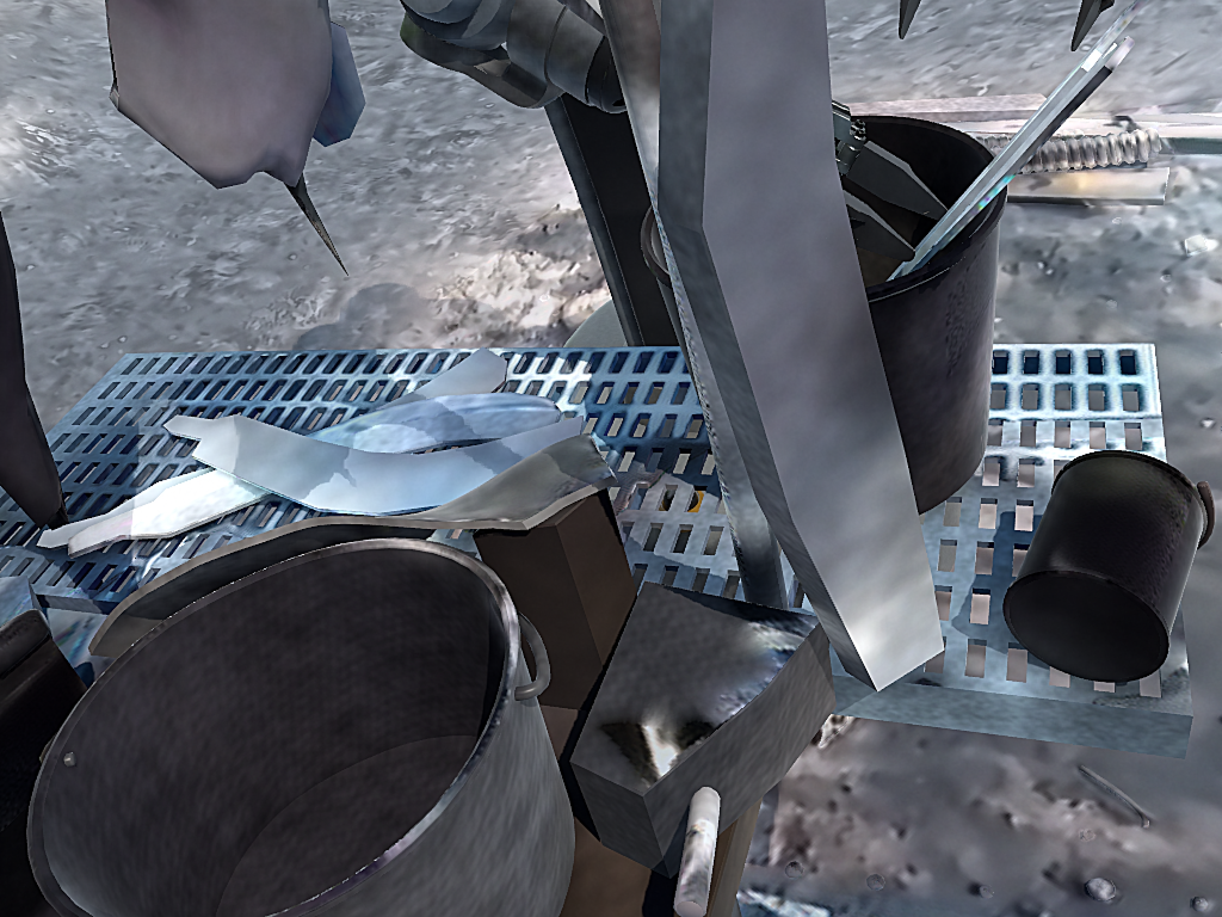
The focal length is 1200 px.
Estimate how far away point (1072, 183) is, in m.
2.04
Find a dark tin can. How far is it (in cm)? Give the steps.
Position in the image: (1084, 592)
Opposite edges: (1068, 674), (1148, 456)
Span in the image = sqrt((1148 - 1068)^2 + (674 - 456)^2) = 232 px
Physical span ≈ 11.6 cm
Depth = focal length * physical span / span in the image = 1200 * 11.6 / 232 = 60.0 cm
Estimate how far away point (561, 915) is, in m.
0.57
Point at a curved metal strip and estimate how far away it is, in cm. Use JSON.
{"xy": [390, 486], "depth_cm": 83.9}
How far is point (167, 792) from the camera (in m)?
0.59
